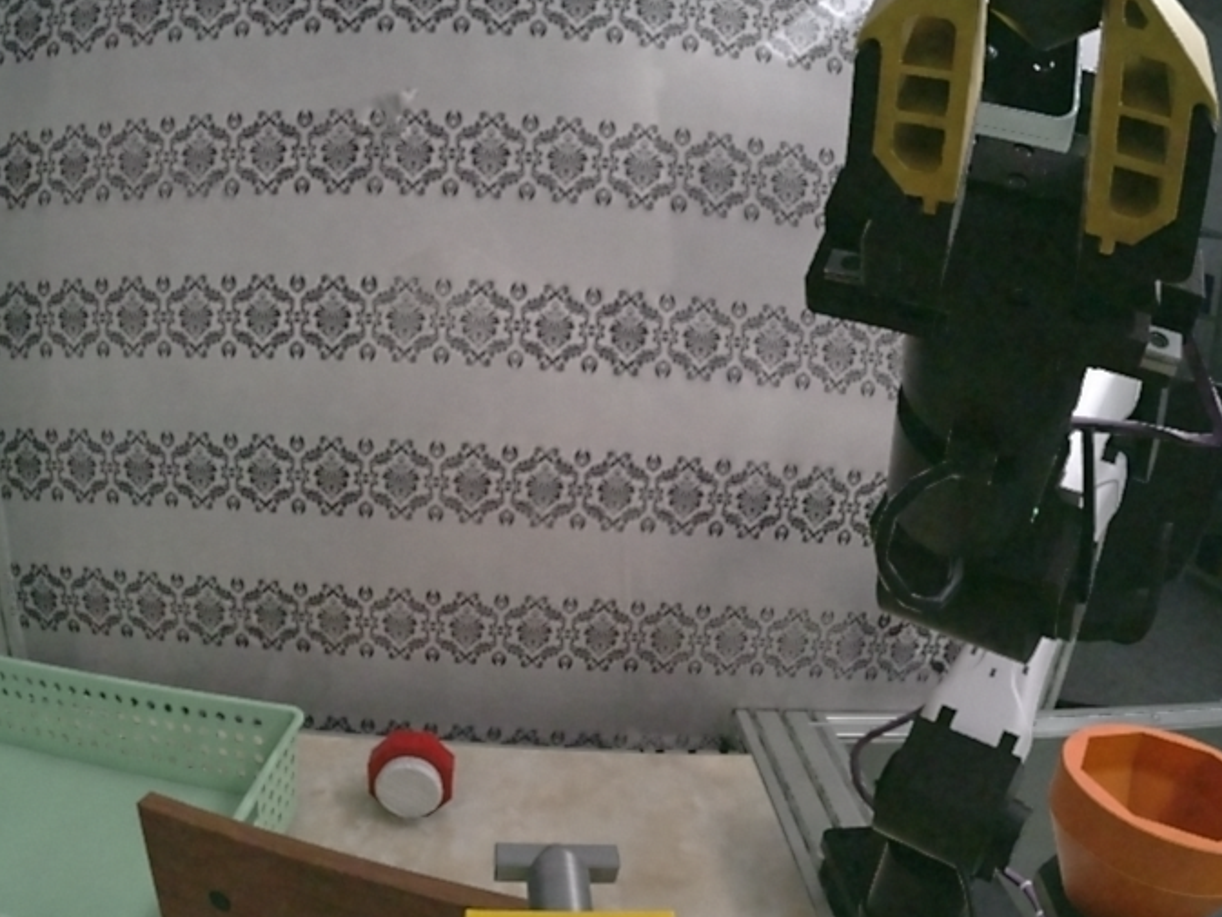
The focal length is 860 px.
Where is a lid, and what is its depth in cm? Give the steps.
Location: (420, 776)
Endpoints: (367, 771), (453, 777)
Size in pixels = √((453 - 367)² + (777 - 771)²) = 86 px
Actual size ≈ 6.2 cm
Distance from the camera = focal length × actual size / size in pixels = 860 × 6.2 / 86 = 62.0 cm
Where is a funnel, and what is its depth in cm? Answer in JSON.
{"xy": [1181, 845], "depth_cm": 11.6}
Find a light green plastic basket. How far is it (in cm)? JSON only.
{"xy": [68, 903], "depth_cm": 45.7}
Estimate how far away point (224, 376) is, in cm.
66.9
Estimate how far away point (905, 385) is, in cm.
23.9
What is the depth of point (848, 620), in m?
0.759
